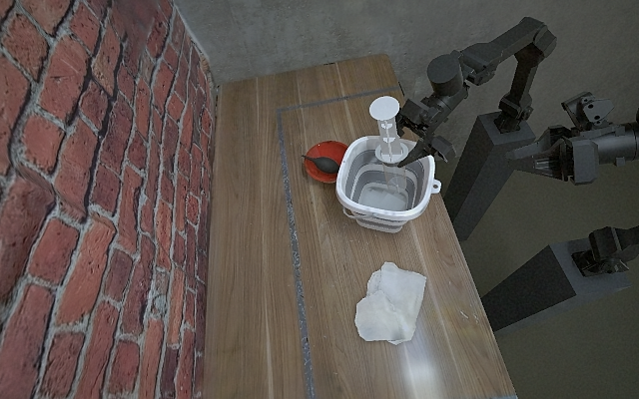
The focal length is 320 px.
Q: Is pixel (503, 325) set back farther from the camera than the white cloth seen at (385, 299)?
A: yep
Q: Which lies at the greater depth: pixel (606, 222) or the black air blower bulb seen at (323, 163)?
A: pixel (606, 222)
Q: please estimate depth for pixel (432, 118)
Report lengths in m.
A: 0.61 m
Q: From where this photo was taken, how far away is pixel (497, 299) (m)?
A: 1.26 m
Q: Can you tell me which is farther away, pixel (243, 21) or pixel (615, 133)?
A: pixel (243, 21)
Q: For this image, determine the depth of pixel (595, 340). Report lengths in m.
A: 1.50 m
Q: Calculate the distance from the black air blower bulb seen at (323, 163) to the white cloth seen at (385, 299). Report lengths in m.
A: 0.46 m
